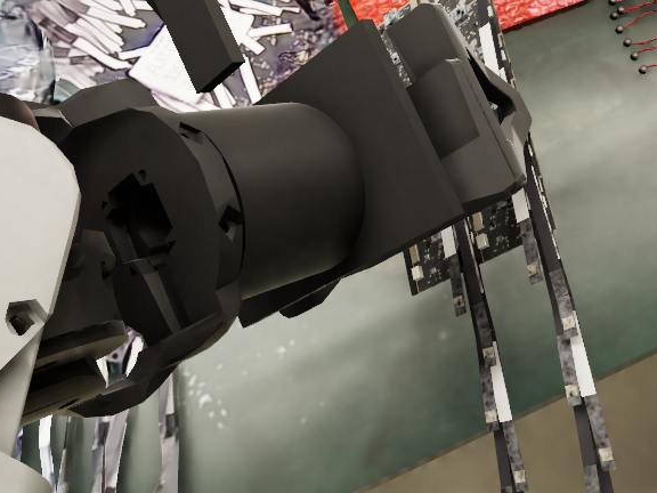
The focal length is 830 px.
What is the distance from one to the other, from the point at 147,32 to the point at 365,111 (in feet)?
1.054

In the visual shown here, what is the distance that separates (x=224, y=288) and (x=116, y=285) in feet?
0.132

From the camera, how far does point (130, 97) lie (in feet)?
0.716

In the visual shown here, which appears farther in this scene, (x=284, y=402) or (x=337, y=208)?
(x=284, y=402)

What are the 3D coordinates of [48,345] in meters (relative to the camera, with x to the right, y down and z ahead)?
(-0.054, 0.019, 0.162)

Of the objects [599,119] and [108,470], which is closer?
[108,470]

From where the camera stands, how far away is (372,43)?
0.246 meters

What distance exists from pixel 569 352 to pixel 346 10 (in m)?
0.314

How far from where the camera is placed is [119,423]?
1.476ft

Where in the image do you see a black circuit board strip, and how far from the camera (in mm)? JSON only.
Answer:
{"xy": [432, 267], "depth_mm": 350}

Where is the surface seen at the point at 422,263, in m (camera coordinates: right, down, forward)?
(0.040, 0.007, 0.355)

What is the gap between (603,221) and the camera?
1.497 feet

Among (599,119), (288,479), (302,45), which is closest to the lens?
(288,479)

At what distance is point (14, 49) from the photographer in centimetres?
50.9

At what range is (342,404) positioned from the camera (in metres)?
0.444

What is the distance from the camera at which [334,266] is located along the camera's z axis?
0.272m

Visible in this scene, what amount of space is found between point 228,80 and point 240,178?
0.306 meters

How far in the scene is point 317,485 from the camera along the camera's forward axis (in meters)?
0.431
